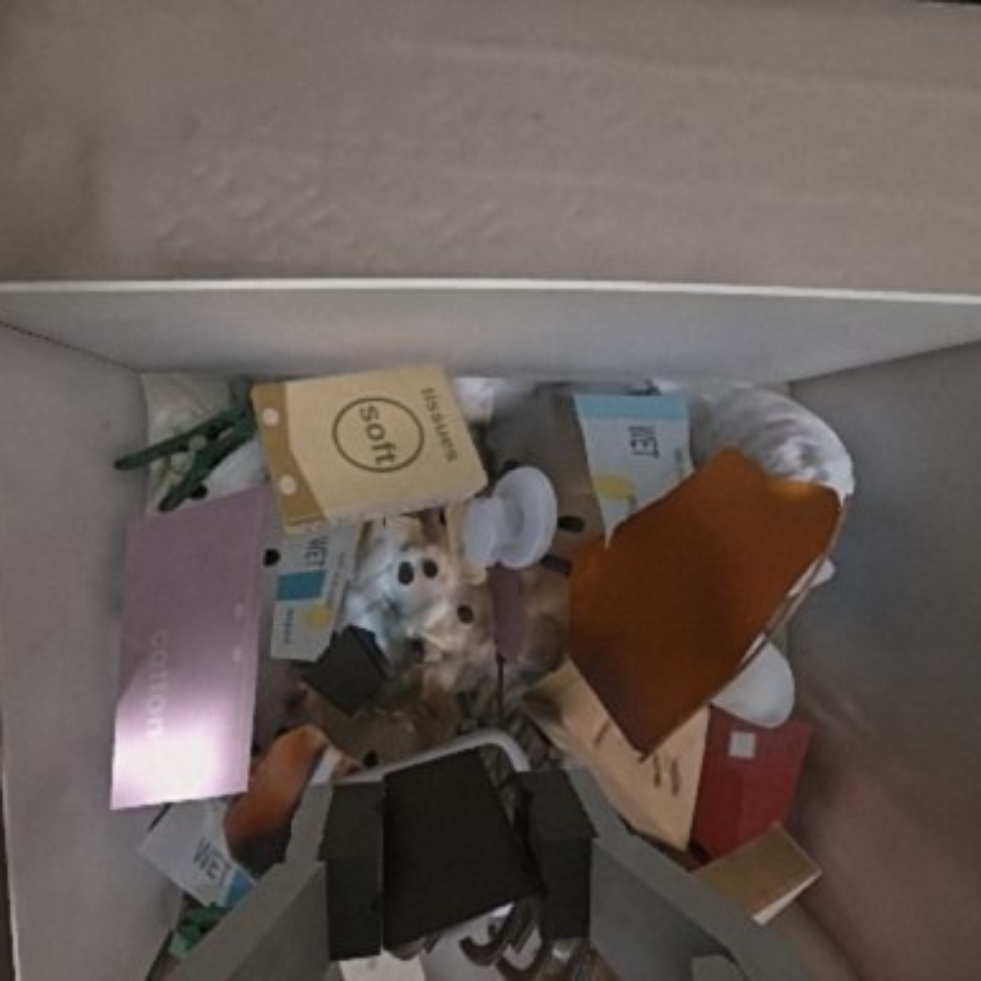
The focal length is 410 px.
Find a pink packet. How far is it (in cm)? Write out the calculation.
Pixel: (182, 739)
Opposite edges: (175, 801), (200, 503)
Size in the image = √((200 - 175)² + (801 - 503)²) = 299 px
True size ≈ 10.6 cm
Depth = focal length × true size / size in the image = 410 × 10.6 / 299 = 14.5 cm
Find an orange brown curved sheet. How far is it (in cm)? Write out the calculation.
Pixel: (668, 647)
Opposite edges: (585, 679), (804, 482)
Size in the image = √((804 - 585)² + (679 - 482)²) = 295 px
True size ≈ 11.2 cm
Depth = focal length × true size / size in the image = 410 × 11.2 / 295 = 15.6 cm
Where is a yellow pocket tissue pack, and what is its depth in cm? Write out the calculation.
Pixel: (425, 461)
Opposite edges: (268, 462), (464, 422)
Size in the image = √((464 - 268)² + (462 - 422)²) = 200 px
True size ≈ 7.2 cm
Depth = focal length × true size / size in the image = 410 × 7.2 / 200 = 14.8 cm
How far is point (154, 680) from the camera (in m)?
0.147
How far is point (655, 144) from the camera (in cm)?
23.4
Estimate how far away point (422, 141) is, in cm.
22.5
